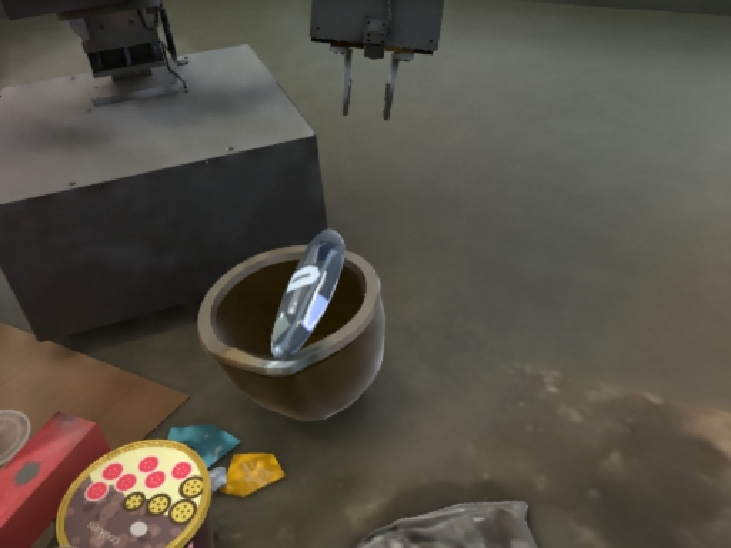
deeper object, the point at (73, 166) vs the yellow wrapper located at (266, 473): point at (73, 166)
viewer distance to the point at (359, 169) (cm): 167.2
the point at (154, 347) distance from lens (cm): 117.5
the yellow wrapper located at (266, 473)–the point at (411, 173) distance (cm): 92.2
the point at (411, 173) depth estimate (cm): 163.3
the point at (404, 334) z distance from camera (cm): 115.4
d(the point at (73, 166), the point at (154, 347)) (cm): 34.1
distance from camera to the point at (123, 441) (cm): 100.0
